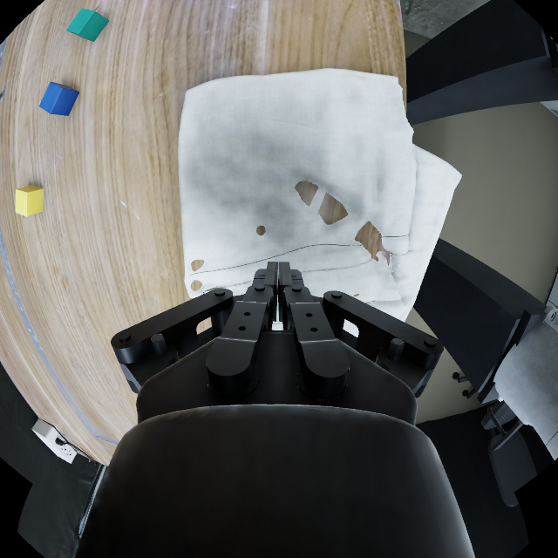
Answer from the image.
Q: Is the white power strip box near <54, 437> or the yellow cube near <29, 195> the nearer one?
A: The yellow cube.
Q: I want to know how far the blue cube near <58, 105> is from the camera.
A: 11.7 centimetres.
Q: camera to the spot at <234, 40> distance pls
A: 12.4 centimetres.
Q: Check if the spot at <160, 39> is closer to camera than the spot at <71, 226>.
A: Yep.
Q: Range to the white cloth near <260, 118>?
A: 14.5 centimetres.
Q: Let me know the depth of the spot at <388, 151>.
A: 14.6 centimetres.
Q: What distance separates the spot at <488, 166> from the camera?
A: 88.1 centimetres.
